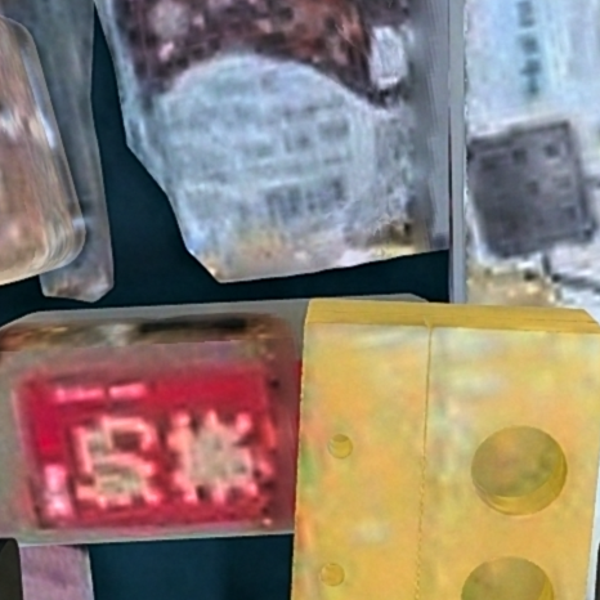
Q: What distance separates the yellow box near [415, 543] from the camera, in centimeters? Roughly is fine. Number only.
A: 23
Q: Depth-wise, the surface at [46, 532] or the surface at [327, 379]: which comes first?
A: surface at [327, 379]
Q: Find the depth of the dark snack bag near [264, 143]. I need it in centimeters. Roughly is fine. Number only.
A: 27
